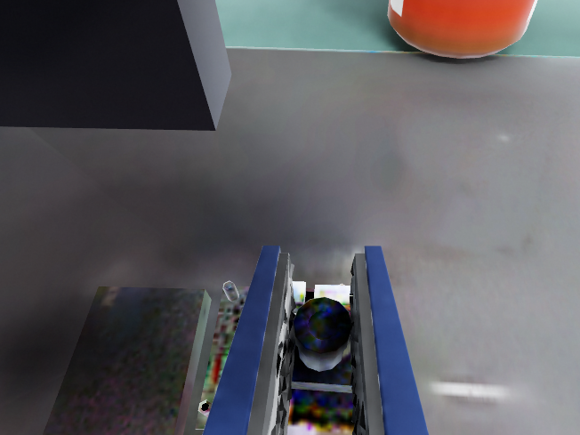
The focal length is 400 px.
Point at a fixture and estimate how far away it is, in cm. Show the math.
Pixel: (116, 358)
Opposite edges: (71, 358), (193, 384)
Size in pixels = sqrt((193 - 71)**2 + (384 - 358)**2) = 125 px
True size ~ 3.4 cm
Distance = focal length * true size / size in pixels = 400 * 3.4 / 125 = 10.9 cm
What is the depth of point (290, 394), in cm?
8.0
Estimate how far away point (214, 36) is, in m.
0.165
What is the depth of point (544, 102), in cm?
18.0
